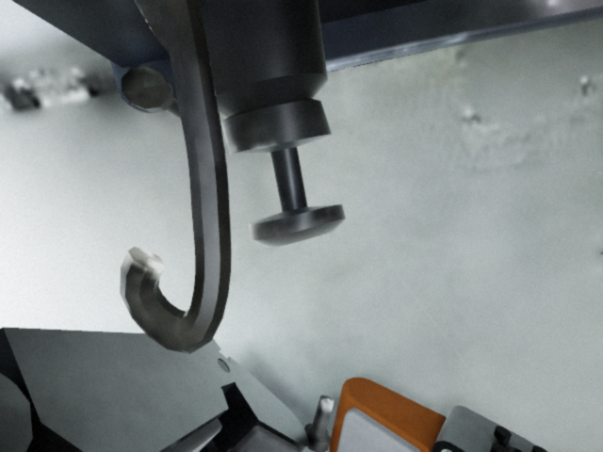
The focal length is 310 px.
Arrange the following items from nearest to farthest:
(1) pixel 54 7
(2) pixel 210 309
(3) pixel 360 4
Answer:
(2) pixel 210 309, (1) pixel 54 7, (3) pixel 360 4

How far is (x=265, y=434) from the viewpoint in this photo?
83mm

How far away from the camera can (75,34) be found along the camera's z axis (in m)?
0.078

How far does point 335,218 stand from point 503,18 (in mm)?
94

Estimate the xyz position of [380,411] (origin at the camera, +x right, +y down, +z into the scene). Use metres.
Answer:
(0.024, 0.057, 0.093)

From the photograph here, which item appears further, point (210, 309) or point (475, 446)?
point (475, 446)

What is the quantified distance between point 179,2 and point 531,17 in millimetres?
118

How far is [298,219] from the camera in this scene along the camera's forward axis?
0.215 feet

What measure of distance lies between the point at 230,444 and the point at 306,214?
0.219ft

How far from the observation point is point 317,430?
10.6cm

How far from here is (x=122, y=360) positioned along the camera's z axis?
55 millimetres

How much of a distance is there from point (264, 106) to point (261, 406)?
83 millimetres

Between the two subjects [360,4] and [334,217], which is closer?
[334,217]

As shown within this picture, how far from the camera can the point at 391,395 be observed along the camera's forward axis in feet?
0.334

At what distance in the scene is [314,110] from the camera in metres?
0.063

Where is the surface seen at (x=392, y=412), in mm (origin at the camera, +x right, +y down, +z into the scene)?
(28, 57, 94)

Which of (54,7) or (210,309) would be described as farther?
(54,7)

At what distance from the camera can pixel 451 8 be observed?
0.328ft

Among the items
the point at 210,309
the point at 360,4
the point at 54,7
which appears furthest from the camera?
the point at 360,4

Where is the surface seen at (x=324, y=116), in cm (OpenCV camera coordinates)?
(0.5, -2.4, 6.7)

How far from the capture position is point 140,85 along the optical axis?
0.067 metres
